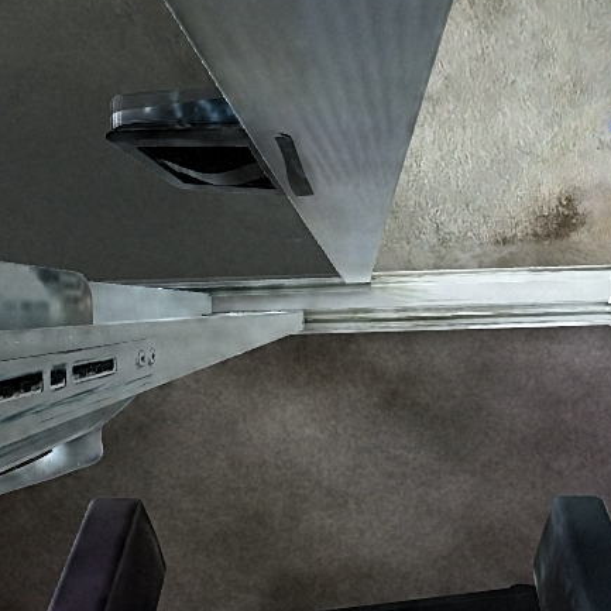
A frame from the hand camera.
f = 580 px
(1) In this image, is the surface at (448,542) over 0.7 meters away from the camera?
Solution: yes
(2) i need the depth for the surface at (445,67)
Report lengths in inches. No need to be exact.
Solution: 52 inches
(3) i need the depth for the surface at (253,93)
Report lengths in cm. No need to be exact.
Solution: 14 centimeters
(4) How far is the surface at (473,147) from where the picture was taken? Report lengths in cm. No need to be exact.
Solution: 132 centimeters
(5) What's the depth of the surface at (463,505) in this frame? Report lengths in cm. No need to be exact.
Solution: 122 centimeters
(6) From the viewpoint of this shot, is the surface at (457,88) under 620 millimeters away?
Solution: no
